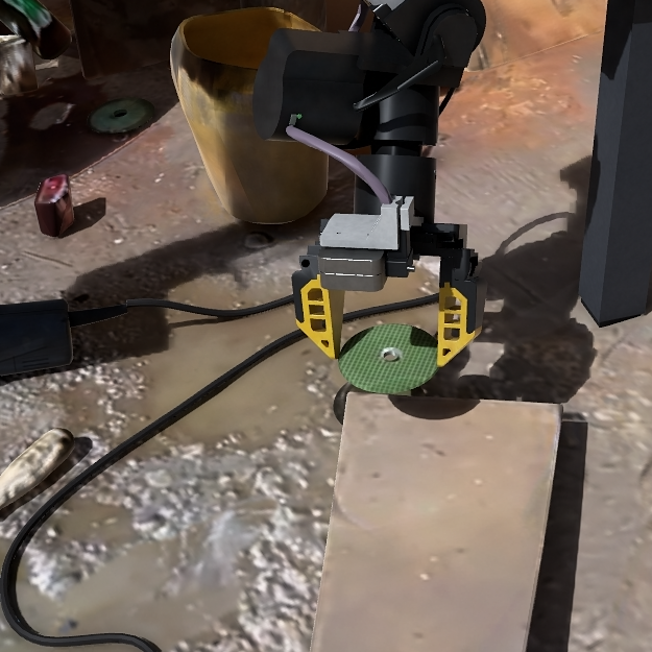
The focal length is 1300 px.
[INFO] the dark red block seen at x=54, y=203 width across (mm): 37
[INFO] the light brown block seen at x=447, y=557 camera range (mm): 840
[INFO] the dark green disc seen at x=144, y=113 → the light brown block seen at x=447, y=557 length (mm): 735
[INFO] measured depth of the dark green disc seen at x=144, y=113 (mm): 1410
[INFO] range the dark red block seen at x=54, y=203 to the black cable seen at x=248, y=361 (mm): 276
